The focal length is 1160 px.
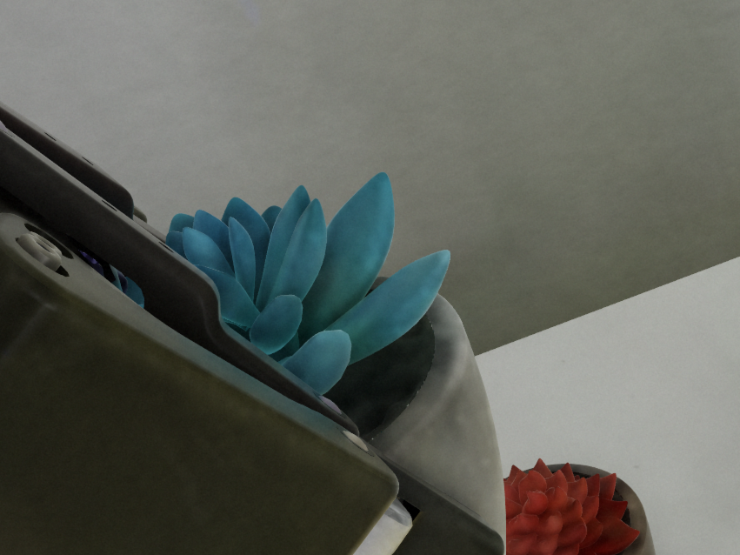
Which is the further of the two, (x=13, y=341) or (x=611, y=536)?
(x=611, y=536)

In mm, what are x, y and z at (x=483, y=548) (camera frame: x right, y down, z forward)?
(17, 41, 177)

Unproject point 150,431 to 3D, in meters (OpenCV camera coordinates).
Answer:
(-0.021, 0.015, 0.111)

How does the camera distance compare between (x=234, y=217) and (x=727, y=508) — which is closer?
(x=234, y=217)

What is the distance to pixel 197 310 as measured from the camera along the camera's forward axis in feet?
0.484

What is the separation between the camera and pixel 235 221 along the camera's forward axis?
183mm

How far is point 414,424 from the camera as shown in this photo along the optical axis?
17.3cm

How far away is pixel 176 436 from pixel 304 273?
71 millimetres

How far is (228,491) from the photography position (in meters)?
0.119

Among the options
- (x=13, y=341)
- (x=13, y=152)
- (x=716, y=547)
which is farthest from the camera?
(x=716, y=547)

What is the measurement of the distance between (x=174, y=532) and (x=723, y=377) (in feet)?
1.229

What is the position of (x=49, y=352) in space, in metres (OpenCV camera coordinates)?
(-0.028, 0.006, 0.101)

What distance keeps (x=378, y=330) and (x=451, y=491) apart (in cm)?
2.7

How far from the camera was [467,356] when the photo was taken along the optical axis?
186 mm

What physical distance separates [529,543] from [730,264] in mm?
233

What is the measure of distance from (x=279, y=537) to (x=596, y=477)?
0.779ft

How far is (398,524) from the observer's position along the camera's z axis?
15.3 centimetres

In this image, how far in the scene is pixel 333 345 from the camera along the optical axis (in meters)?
0.164

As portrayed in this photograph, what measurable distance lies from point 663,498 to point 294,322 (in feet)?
0.905

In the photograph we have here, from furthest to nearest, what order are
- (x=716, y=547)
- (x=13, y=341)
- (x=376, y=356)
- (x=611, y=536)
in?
(x=716, y=547)
(x=611, y=536)
(x=376, y=356)
(x=13, y=341)

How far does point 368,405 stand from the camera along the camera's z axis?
184mm

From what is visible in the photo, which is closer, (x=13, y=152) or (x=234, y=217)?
(x=13, y=152)

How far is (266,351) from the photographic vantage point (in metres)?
0.182
